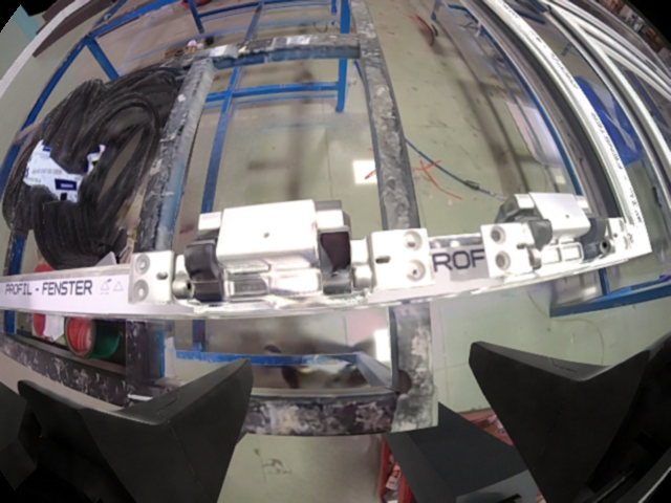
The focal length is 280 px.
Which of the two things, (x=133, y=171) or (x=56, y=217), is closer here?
(x=56, y=217)

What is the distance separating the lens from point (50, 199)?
0.248 metres

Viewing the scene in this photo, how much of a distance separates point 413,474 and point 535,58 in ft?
2.967

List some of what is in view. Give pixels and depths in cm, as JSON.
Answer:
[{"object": "blue hose", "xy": [467, 181], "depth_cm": 121.6}]

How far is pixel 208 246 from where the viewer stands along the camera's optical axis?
0.578 ft

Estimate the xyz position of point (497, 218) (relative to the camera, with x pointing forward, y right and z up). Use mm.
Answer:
(232, 155, 32)

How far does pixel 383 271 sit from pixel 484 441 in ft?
1.437

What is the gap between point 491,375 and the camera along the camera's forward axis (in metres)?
0.080

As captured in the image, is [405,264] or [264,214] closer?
[405,264]

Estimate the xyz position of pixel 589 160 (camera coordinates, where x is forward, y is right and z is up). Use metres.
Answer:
(0.319, 0.446, 0.159)

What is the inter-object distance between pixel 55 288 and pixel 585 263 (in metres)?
0.630

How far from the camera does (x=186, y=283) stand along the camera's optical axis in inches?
6.86

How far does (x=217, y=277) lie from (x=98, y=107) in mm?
398

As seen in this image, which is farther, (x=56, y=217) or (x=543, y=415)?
(x=56, y=217)

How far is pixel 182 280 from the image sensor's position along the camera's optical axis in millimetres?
175

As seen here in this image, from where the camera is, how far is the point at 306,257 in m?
0.193

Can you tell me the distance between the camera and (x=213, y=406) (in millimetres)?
63

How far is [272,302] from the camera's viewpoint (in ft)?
0.694
